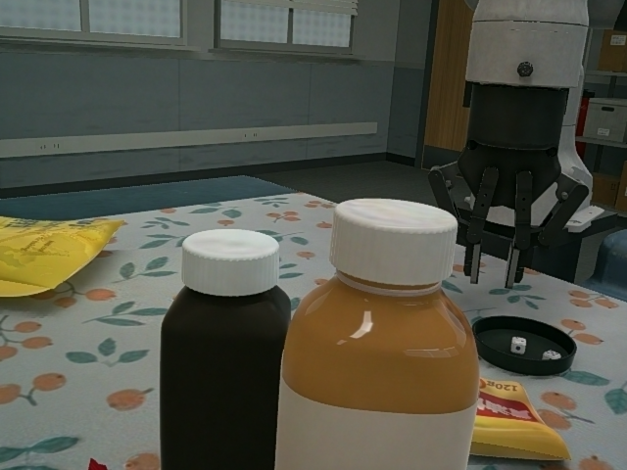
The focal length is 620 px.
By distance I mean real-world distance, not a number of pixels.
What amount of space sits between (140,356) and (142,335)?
0.037m

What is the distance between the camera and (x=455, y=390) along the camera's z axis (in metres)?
0.174

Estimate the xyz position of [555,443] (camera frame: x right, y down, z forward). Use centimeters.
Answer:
(14.6, 12.6, 37.4)

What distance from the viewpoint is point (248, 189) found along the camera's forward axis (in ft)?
3.450

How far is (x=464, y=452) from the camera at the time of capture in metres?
0.184

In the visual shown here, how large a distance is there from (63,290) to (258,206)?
0.394 metres

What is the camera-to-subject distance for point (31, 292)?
21.10 inches

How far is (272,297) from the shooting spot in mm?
262

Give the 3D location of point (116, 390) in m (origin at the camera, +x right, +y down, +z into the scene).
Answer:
(-0.138, 0.108, 0.432)

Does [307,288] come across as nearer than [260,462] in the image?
No

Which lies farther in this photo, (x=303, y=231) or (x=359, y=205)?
(x=303, y=231)

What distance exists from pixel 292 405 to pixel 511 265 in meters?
0.399

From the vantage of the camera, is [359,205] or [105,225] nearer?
[359,205]

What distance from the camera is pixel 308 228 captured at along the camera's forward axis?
84.0 cm

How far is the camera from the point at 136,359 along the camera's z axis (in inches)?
18.66

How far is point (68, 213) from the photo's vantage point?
85.2cm

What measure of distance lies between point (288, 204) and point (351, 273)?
2.592 feet
